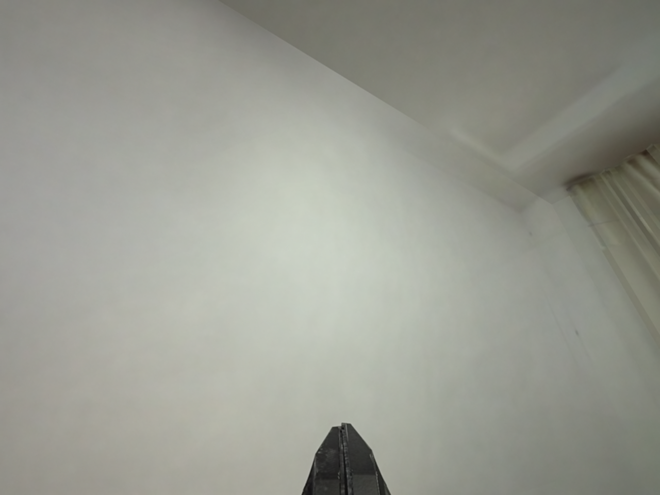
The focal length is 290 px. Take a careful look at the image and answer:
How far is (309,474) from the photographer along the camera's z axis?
0.288ft

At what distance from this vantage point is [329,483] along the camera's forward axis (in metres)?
0.079

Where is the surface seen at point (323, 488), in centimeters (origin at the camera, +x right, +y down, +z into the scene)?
(-0.2, 6.6, 7.8)

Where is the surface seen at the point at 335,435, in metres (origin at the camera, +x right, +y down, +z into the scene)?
(0.002, 0.068, 0.103)

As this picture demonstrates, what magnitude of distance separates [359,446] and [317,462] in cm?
1.5

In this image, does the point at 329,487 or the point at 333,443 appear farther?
the point at 333,443

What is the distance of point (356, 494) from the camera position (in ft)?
0.248

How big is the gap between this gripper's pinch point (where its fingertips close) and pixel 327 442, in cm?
1.5

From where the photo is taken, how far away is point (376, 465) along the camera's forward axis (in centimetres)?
8.9

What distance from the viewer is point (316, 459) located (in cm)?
9.0

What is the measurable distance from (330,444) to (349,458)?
0.012 m

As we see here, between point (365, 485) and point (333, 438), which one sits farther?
point (333, 438)

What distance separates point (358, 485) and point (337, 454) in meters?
0.015

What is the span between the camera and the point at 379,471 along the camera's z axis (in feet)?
0.288

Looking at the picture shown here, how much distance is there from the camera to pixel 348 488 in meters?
0.078

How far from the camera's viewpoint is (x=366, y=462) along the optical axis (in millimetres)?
86

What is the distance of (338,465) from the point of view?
8.6 centimetres

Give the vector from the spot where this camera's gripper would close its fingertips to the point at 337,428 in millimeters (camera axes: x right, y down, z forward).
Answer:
(-1, -2, -3)

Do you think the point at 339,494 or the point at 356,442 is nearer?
the point at 339,494

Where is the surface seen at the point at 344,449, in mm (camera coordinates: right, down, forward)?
(5, 67, 94)
